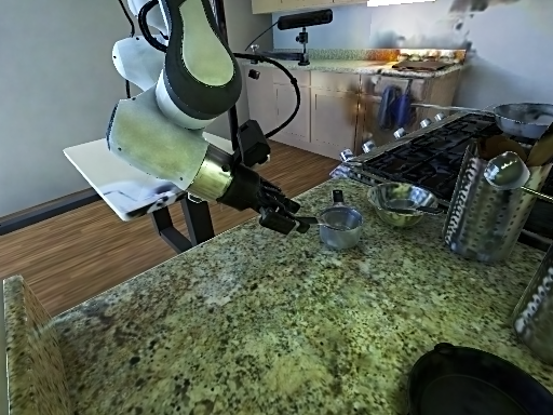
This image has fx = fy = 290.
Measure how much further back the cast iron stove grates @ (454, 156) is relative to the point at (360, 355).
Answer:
457 millimetres
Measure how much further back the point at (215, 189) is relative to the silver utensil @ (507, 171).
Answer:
109 millimetres
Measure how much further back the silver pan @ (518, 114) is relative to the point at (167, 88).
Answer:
678 millimetres
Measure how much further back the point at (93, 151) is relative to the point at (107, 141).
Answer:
795 millimetres
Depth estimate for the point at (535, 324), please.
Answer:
366 millimetres
